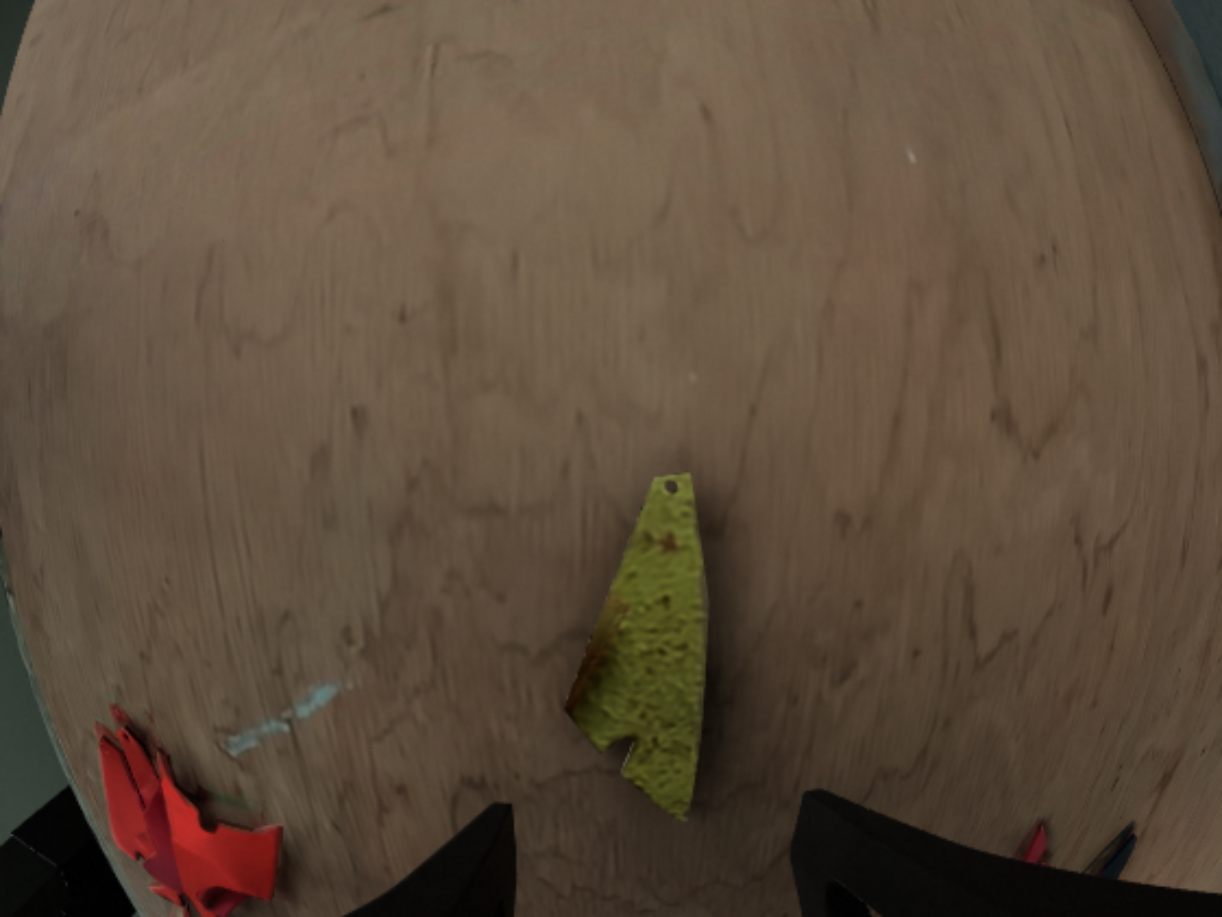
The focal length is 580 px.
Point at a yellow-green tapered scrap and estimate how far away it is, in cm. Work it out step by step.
Location: (658, 654)
Edge pixels: (590, 638), (705, 648)
Apparent span = √((705 − 590)² + (648 − 638)²) = 115 px
Actual span ≈ 2.3 cm
Depth = focal length × actual span / apparent span = 580 × 2.3 / 115 = 11.6 cm
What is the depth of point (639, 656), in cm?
11.3
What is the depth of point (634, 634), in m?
0.113
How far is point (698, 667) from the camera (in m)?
0.113
